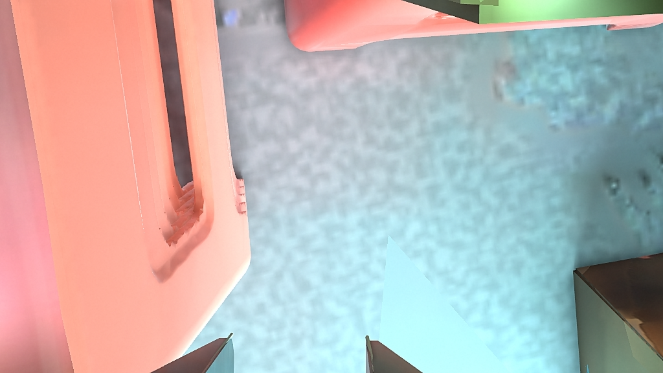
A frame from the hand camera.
The camera is separated from pixel (35, 105) by 219 millimetres.
The camera is separated from pixel (0, 259) by 222 millimetres.
The camera is separated from pixel (67, 17) by 243 millimetres.
The camera is separated from pixel (201, 242) by 403 millimetres.
The camera is separated from pixel (136, 85) by 318 millimetres.
The camera is separated from pixel (298, 33) by 595 millimetres.
Looking through the camera, pixel (52, 72) is about 229 millimetres away.
Measured point to point, pixel (298, 33) and pixel (136, 85) are 291 millimetres apart.
